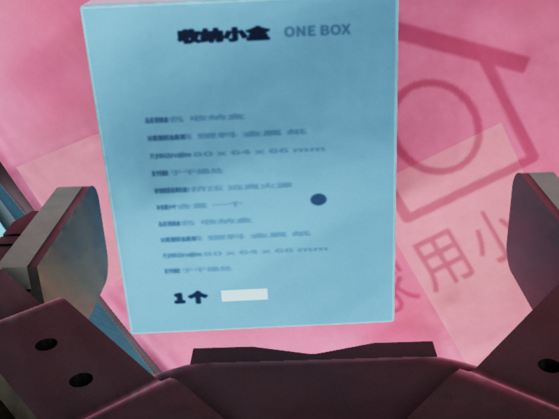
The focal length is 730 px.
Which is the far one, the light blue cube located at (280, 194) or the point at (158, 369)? the point at (158, 369)
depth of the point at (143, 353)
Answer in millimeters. 280 mm
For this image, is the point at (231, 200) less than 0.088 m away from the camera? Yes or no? no
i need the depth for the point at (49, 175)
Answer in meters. 0.255 m
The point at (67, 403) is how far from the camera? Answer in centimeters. 7.5 cm
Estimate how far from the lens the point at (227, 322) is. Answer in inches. 7.6 in
